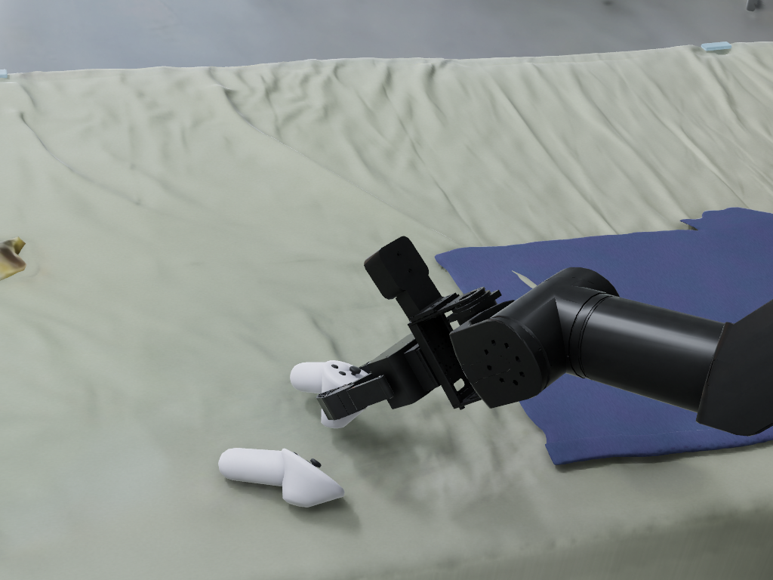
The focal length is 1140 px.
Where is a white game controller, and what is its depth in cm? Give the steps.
Position in the image: (248, 467)
Opposite edges: (222, 453), (344, 496)
Size in pixels = √((344 - 222)² + (496 - 453)²) = 129 px
Real size ≈ 13.7 cm
Depth = focal length · real size / size in pixels = 1140 · 13.7 / 129 = 121.1 cm
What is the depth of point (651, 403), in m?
1.368
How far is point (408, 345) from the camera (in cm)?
114.3
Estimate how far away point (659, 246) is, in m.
1.666
